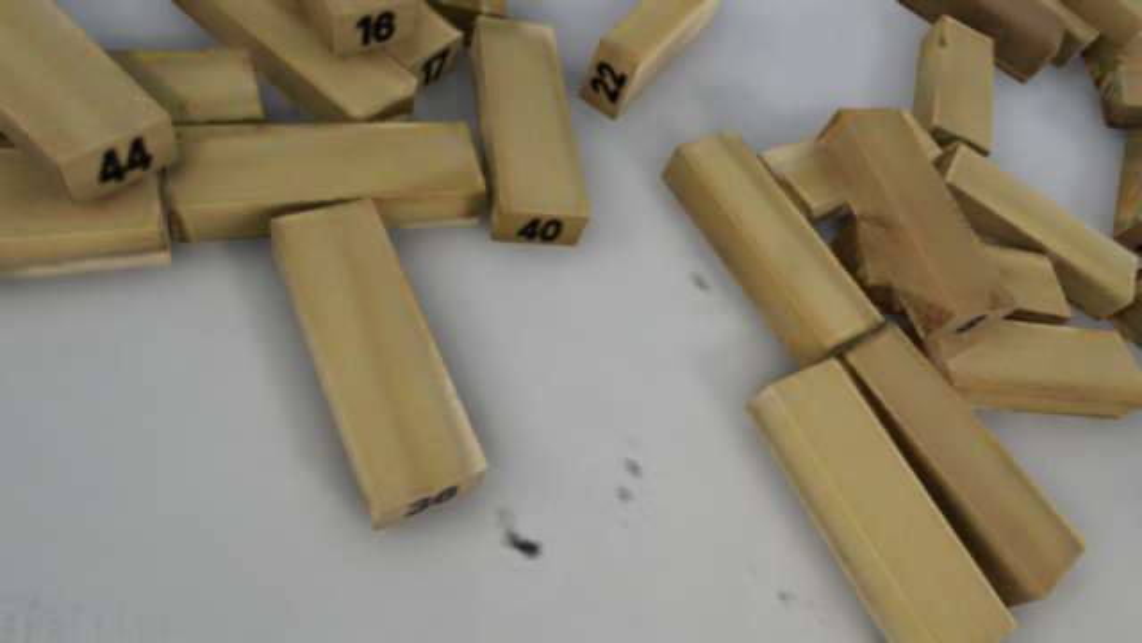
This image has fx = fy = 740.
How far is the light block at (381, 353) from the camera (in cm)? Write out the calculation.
Physical size ≈ 1.8 cm
Edges: (317, 377), (431, 335)
Size in the image = √((431 - 317)² + (377 - 335)²) = 121 px
Distance from the camera = focal length · physical size / size in the image = 740 · 1.8 / 121 = 11.0 cm
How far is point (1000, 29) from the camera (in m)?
0.214
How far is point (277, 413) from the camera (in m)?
0.111
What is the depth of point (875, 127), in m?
0.156
